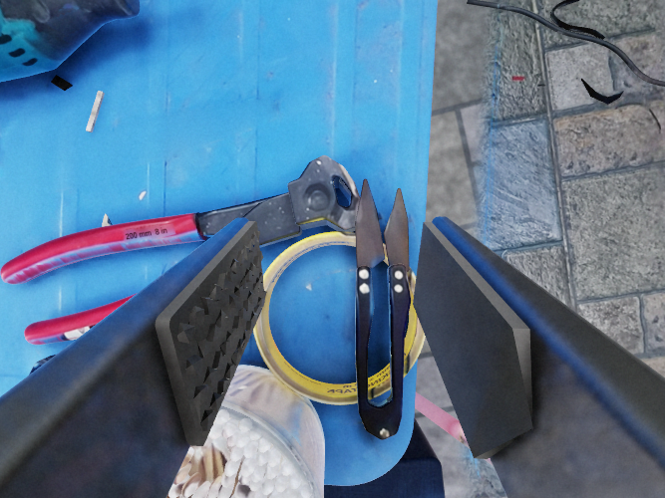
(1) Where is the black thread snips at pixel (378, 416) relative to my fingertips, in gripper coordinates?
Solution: 22 millimeters to the right / 90 millimeters down / 29 millimeters forward
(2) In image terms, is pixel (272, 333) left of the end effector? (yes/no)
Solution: yes
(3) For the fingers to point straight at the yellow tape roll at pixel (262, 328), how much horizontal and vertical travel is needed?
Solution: 37 millimeters to the left / 59 millimeters down
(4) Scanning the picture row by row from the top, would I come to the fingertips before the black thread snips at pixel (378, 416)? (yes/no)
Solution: yes
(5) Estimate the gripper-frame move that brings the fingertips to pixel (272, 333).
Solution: 35 millimeters to the left / 71 millimeters down / 67 millimeters forward
